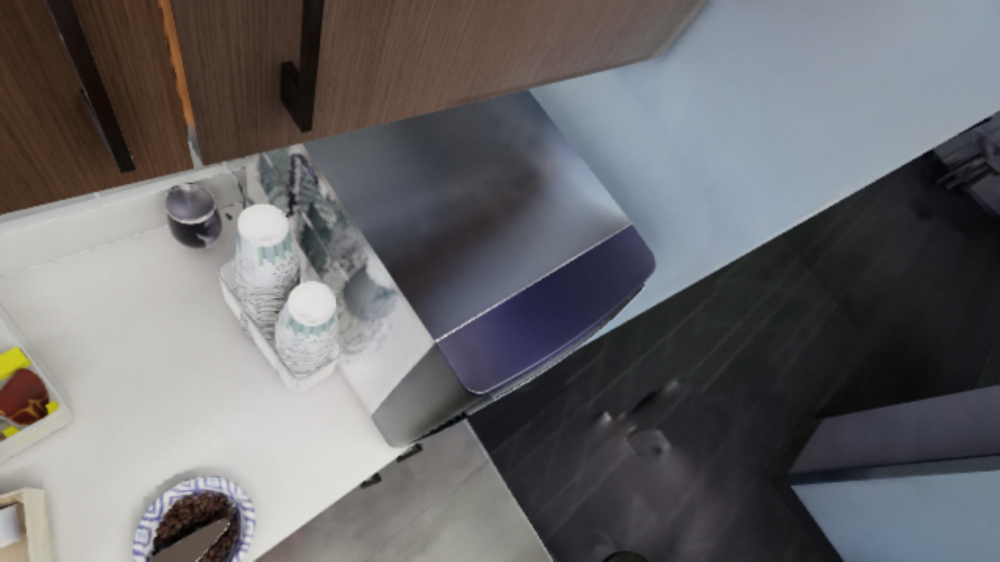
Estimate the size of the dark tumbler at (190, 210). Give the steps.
Real size ≈ 11.2 cm
Endpoints: (182, 186), (203, 247)
Size in pixels = √((203 - 182)² + (247 - 186)²) = 65 px
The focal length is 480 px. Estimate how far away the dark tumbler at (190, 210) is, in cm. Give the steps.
Distance from the camera = focal length × real size / size in pixels = 480 × 11.2 / 65 = 82.7 cm
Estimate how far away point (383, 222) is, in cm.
56.2
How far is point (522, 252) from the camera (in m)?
0.62
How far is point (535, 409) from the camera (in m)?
1.97
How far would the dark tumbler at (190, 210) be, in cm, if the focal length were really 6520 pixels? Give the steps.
Distance from the camera = focal length × real size / size in pixels = 6520 × 11.2 / 65 = 1123.4 cm
